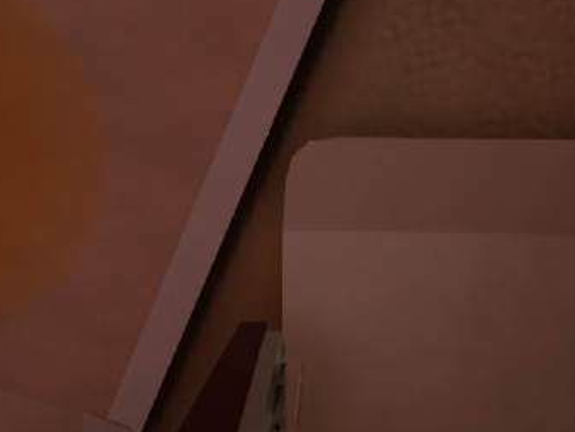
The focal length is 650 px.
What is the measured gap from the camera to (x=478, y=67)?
95 millimetres

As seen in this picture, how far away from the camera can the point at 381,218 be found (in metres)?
0.098

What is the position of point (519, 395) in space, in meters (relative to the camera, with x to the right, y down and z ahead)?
(0.037, 0.028, 0.102)

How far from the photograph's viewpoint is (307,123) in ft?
0.322

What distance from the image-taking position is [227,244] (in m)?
0.102

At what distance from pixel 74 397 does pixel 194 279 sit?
0.086ft

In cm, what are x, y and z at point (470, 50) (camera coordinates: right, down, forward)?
(2.7, -2.5, 9.5)

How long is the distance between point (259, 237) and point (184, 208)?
0.013m

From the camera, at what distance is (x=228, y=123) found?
9.3 cm

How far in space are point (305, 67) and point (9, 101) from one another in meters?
0.041

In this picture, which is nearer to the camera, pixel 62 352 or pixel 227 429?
pixel 227 429

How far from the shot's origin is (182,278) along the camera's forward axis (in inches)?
3.85

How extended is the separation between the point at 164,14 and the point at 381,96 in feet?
0.109

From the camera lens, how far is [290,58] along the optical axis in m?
0.090

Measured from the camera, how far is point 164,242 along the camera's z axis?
97 mm

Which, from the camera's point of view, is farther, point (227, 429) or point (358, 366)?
point (358, 366)

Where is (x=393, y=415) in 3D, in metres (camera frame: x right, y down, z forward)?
(0.017, 0.032, 0.104)

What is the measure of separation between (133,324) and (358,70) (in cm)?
5.1

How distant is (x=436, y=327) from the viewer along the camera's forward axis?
0.332ft

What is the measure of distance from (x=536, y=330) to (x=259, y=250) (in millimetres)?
45
